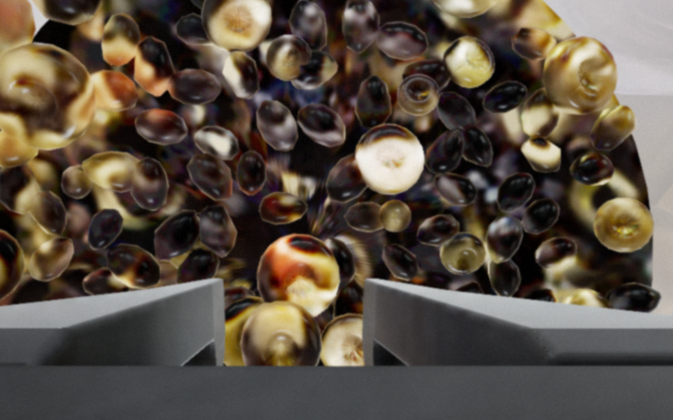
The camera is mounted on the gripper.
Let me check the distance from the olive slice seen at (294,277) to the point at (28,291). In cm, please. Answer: 6.8 cm
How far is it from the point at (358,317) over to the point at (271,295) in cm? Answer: 2.1 cm
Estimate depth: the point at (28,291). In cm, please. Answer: 14.6 cm
